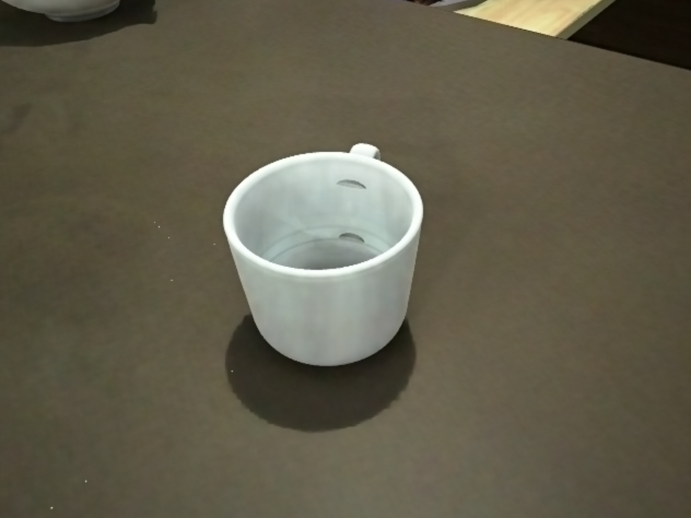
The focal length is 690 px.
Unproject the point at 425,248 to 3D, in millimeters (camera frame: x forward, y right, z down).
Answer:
(400, 47, -6)

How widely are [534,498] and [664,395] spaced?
8.6 centimetres

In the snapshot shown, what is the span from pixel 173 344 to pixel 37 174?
20.0 cm

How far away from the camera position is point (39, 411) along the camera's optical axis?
32.4 centimetres

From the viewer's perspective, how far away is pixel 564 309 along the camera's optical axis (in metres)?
0.360

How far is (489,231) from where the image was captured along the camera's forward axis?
0.410 meters

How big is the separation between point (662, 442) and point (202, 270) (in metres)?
0.249

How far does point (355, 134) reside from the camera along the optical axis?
0.495 m

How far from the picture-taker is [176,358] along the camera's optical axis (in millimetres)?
345

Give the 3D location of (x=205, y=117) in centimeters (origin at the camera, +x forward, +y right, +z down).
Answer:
(52.1, -10.6, -10.7)

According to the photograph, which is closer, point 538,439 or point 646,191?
point 538,439

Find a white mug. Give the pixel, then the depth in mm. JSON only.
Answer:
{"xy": [303, 279], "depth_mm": 281}

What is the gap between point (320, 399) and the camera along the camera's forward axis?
0.323 meters

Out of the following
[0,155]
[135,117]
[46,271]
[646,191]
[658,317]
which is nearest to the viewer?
[658,317]

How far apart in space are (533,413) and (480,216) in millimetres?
144

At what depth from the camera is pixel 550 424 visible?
0.309 meters

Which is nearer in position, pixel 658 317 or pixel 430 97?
pixel 658 317

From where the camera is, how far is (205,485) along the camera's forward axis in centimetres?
29.2
